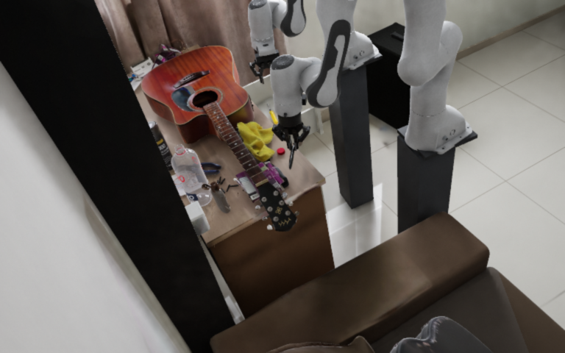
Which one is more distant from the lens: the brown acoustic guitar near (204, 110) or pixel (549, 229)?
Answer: pixel (549, 229)
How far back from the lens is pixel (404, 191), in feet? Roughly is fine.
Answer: 6
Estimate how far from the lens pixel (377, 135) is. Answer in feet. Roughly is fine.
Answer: 10
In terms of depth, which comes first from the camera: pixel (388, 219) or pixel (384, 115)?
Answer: pixel (388, 219)
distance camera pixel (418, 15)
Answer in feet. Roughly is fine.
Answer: 4
